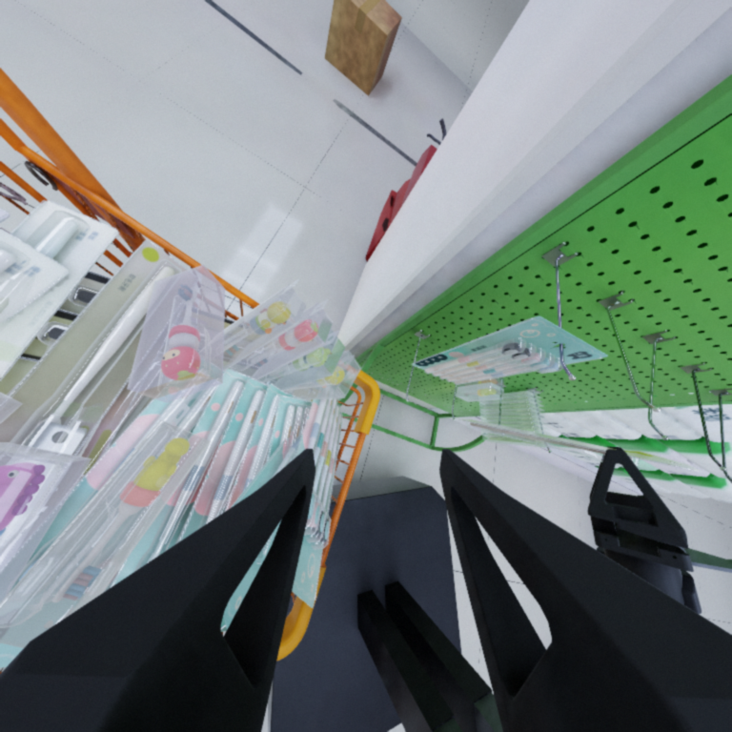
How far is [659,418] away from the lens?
701 mm

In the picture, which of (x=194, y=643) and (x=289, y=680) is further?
(x=289, y=680)

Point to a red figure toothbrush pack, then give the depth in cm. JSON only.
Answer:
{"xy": [192, 336], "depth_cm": 18.0}

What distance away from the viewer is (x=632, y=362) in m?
0.445

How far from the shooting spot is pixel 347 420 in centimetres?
106.8

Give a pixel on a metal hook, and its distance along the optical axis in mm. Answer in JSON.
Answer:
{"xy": [608, 302], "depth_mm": 345}

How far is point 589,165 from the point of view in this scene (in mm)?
241

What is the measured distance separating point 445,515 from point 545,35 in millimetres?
1195

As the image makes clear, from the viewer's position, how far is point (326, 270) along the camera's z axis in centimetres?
121.4

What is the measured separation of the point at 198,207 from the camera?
103.1cm

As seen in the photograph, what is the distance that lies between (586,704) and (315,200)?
1.627m

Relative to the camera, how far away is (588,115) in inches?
8.23

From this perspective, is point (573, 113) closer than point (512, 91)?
Yes

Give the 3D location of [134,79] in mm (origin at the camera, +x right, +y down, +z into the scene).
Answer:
(-1061, -1314, 1053)

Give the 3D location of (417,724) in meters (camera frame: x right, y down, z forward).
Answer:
(0.094, 0.653, 0.417)

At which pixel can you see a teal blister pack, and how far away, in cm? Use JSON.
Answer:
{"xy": [496, 351], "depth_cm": 29.9}

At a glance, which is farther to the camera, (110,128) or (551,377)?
(110,128)

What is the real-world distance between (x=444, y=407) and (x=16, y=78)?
7.003 ft

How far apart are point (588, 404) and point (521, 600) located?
1278mm

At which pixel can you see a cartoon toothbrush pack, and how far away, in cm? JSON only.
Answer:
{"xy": [21, 620], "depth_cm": 12.4}

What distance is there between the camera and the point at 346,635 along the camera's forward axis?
2.177 feet
